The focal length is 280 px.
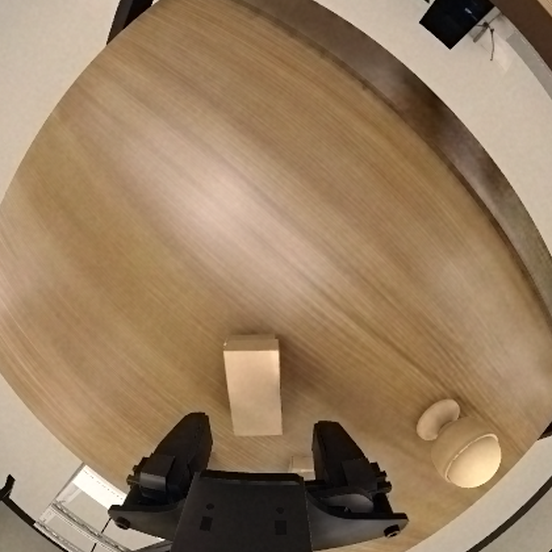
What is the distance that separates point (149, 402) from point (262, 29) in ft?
0.934

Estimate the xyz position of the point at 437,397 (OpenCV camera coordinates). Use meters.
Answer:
(0.128, 0.100, 0.184)

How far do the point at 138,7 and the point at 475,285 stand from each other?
1.120 ft

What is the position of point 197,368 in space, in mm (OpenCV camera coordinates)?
(-52, 63, 176)

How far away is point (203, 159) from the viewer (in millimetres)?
156

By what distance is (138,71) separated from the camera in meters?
0.144

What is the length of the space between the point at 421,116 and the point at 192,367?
9.18 inches

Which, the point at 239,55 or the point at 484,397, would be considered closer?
the point at 239,55

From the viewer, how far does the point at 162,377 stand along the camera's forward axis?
0.177 metres

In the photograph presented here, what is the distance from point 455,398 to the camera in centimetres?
18.6

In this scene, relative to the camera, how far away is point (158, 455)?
0.282 feet

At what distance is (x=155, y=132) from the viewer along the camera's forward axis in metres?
0.152

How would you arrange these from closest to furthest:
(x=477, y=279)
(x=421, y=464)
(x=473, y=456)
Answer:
1. (x=473, y=456)
2. (x=477, y=279)
3. (x=421, y=464)

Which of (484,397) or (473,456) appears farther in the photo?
(484,397)

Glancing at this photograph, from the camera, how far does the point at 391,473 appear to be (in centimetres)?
19.7

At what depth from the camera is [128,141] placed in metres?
0.153

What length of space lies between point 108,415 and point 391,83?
0.334m
